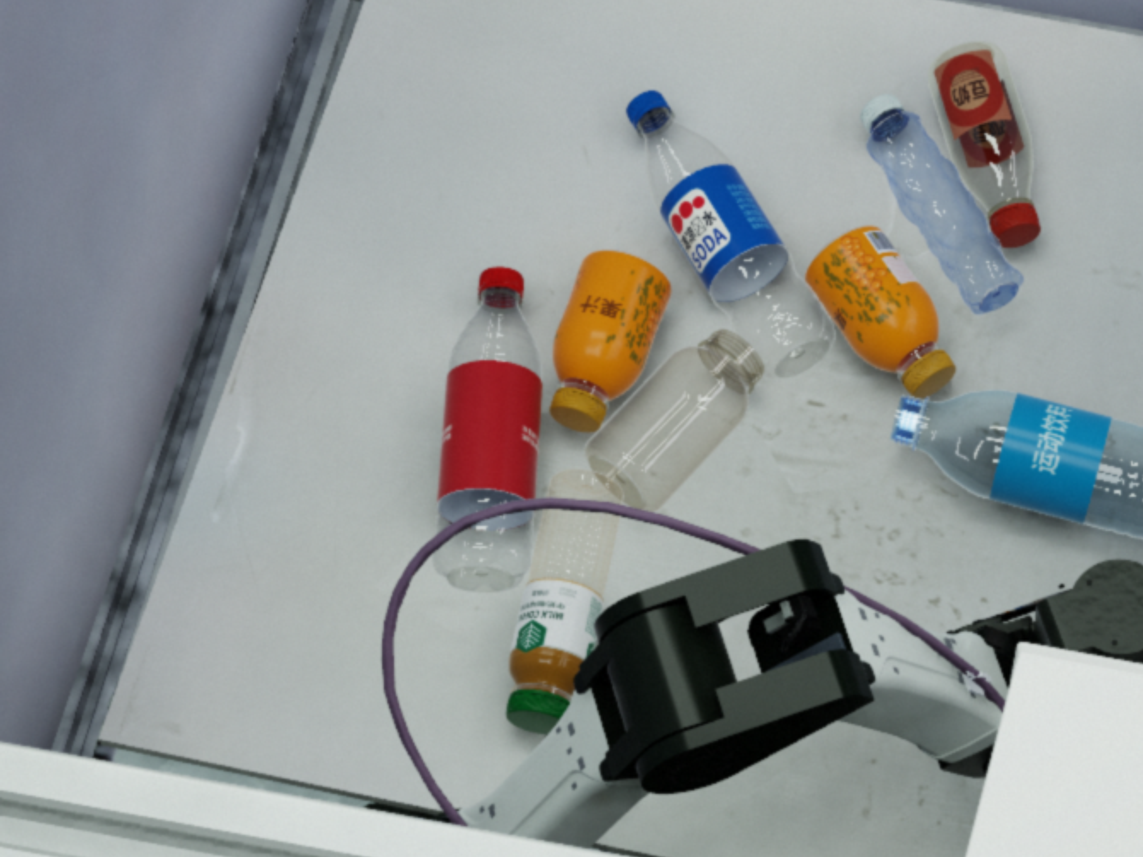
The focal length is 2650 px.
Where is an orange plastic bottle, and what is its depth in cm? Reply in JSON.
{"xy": [620, 316], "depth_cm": 178.5}
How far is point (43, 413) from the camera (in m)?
1.60
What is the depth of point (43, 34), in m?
1.49
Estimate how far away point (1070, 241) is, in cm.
190.2
